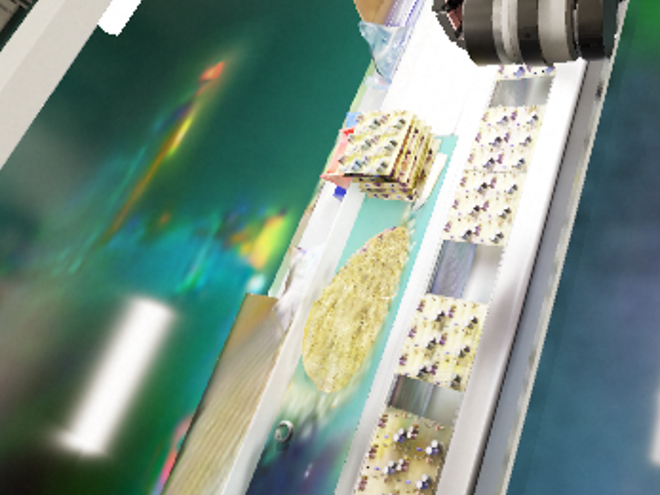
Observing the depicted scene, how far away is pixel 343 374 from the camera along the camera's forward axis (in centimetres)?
111.1

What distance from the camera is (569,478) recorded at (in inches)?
60.76

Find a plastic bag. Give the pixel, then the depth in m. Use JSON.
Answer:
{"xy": [383, 50], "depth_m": 1.412}

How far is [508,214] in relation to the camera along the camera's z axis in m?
1.03

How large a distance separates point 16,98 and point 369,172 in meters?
0.69

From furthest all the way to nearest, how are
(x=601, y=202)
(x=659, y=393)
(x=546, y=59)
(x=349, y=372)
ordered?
(x=601, y=202), (x=659, y=393), (x=349, y=372), (x=546, y=59)

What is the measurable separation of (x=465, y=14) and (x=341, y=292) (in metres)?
0.65

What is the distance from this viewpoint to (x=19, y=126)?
0.56 meters

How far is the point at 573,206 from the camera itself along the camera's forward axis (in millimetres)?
1095

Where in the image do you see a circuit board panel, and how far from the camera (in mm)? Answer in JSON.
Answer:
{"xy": [465, 217], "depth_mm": 1084}

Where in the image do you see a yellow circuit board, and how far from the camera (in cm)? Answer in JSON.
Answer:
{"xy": [520, 132], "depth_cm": 109.2}

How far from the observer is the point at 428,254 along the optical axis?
43.69 inches

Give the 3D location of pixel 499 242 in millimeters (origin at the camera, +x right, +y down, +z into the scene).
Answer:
(312, -9, 1018)

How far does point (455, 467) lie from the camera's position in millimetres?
905

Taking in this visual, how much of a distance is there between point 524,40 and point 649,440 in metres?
1.29

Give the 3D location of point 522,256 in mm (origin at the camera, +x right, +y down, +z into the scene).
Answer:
(341, 15, 977)

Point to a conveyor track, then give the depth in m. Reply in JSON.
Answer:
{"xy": [472, 490], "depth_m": 0.873}

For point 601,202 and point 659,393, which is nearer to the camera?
point 659,393

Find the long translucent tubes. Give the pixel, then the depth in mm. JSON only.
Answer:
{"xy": [407, 0], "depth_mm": 1458}

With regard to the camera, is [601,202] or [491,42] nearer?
[491,42]

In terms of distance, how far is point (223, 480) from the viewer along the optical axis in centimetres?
117.4

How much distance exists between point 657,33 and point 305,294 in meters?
1.69
